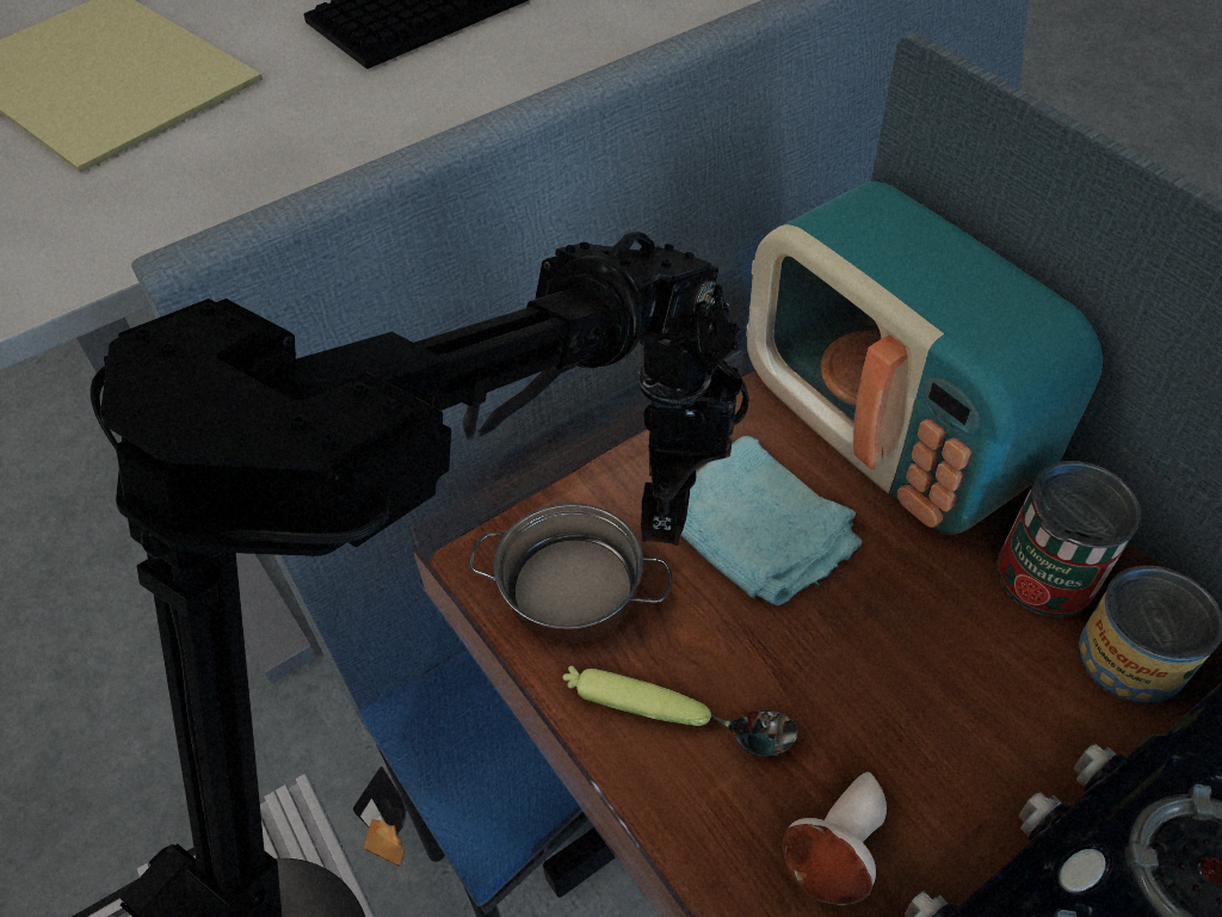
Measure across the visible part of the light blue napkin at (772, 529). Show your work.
Actual size ~ 12.2 cm
Edges: (699, 469), (828, 575)
Size in the image = sqrt((828 - 699)**2 + (575 - 469)**2) = 167 px
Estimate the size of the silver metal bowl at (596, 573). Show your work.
Actual size ~ 9.8 cm
Edges: (517, 618), (623, 520)
Size in the image = sqrt((623 - 517)**2 + (618 - 520)**2) = 144 px
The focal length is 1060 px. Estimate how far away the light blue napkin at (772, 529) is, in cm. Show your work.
Distance = focal length * actual size / size in the image = 1060 * 12.2 / 167 = 77.4 cm
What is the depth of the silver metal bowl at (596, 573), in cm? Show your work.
Distance = focal length * actual size / size in the image = 1060 * 9.8 / 144 = 72.1 cm
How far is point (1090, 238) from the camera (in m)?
0.658
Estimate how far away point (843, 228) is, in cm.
72.4
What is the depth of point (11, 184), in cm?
99.8
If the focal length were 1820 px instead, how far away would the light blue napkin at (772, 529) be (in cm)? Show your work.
Distance = focal length * actual size / size in the image = 1820 * 12.2 / 167 = 133.0 cm
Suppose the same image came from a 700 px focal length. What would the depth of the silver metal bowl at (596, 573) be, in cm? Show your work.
Distance = focal length * actual size / size in the image = 700 * 9.8 / 144 = 47.6 cm
